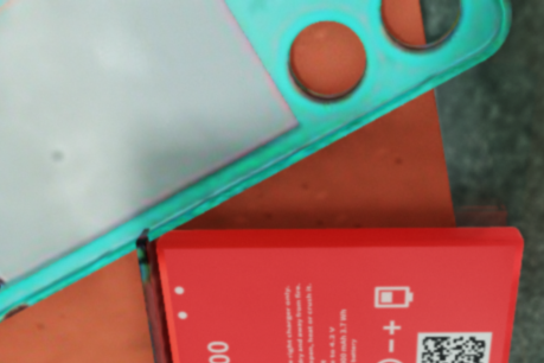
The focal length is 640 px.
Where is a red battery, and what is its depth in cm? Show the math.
Pixel: (427, 333)
Edge pixels: (149, 327), (513, 326)
Size in the image = √((513 - 149)² + (327 - 326)²) = 364 px
Real size ≈ 6.9 cm
Depth = focal length · real size / size in the image = 640 · 6.9 / 364 = 12.1 cm
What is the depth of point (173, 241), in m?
0.116
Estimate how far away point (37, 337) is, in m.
0.131
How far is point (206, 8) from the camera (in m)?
0.101
